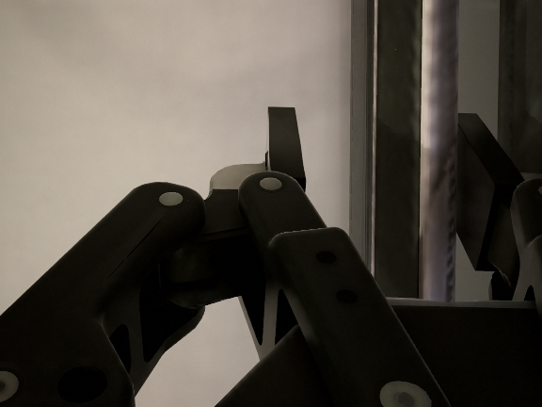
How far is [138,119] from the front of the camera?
0.36 metres

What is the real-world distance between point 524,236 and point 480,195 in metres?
0.03

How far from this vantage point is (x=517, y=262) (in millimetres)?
133

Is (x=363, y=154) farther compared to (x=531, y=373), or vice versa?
(x=363, y=154)

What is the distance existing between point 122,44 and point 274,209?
0.27 m

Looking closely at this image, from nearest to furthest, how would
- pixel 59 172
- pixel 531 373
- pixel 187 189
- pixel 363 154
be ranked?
pixel 531 373 → pixel 187 189 → pixel 363 154 → pixel 59 172

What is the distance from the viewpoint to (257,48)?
0.36m

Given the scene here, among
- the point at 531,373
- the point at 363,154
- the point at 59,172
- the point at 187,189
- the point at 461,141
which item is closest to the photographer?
the point at 531,373

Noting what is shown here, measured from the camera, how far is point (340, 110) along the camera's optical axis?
36.1cm

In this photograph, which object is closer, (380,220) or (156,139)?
(380,220)

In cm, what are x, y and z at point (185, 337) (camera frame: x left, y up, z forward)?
(4.6, -7.2, 35.9)

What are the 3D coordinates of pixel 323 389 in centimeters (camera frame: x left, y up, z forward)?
(-0.7, -2.3, 8.4)

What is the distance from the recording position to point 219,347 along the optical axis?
0.36 metres

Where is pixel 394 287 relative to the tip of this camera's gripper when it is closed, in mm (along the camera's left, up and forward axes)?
(-5, -35, -11)

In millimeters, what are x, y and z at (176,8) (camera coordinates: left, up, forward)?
(51, 105, 357)

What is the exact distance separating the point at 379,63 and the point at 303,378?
10.2 cm

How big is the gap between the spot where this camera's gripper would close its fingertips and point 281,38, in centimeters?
20.3

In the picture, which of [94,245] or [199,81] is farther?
[199,81]

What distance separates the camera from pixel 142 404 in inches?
14.12

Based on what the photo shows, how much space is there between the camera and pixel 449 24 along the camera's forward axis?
15.1cm

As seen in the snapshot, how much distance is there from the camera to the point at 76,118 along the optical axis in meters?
0.36

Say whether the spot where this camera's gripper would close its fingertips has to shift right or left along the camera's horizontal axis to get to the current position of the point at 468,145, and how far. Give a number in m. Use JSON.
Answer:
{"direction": "right", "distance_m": 0.020}

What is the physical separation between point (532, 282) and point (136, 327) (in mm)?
62

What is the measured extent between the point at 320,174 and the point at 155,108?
96 millimetres

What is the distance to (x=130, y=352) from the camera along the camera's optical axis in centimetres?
10.6

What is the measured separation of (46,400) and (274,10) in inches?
12.20

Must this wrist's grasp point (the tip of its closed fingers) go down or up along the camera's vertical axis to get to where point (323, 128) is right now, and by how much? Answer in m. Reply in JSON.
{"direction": "up", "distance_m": 0.025}
